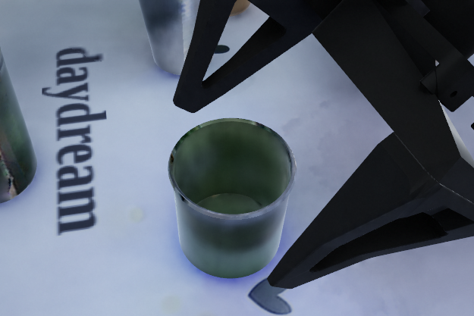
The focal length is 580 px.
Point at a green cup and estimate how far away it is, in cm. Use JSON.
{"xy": [224, 230], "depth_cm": 33.2}
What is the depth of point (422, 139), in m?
0.16
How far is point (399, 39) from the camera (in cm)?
17.5
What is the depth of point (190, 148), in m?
0.37
